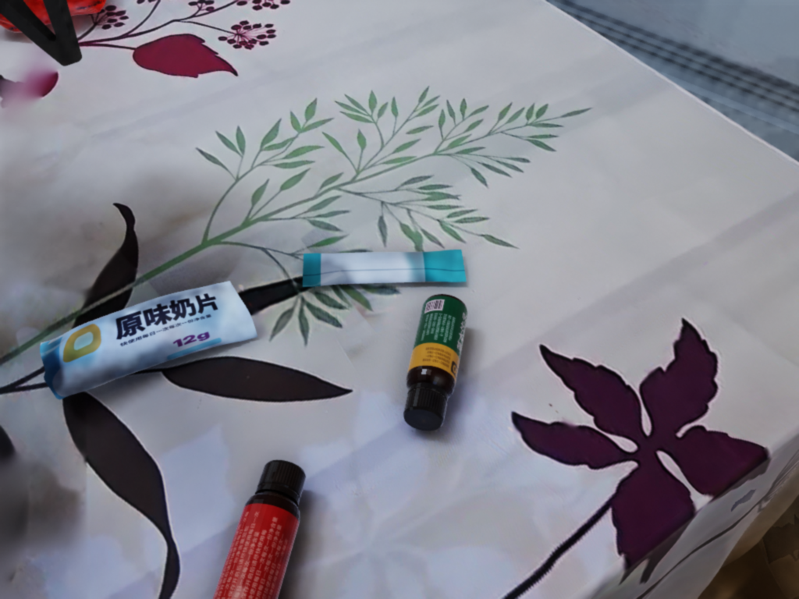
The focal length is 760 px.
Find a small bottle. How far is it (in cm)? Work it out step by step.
Location: (264, 536)
Edge pixels: (232, 542), (288, 560)
Apparent span = sqrt((288 - 232)^2 + (560 - 542)^2) = 59 px
True span: about 2.5 cm
Distance from the camera = focal length * true span / apparent span = 760 * 2.5 / 59 = 32.2 cm
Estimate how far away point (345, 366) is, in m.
0.403
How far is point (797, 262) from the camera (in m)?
0.459
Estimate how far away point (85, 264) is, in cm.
44.7
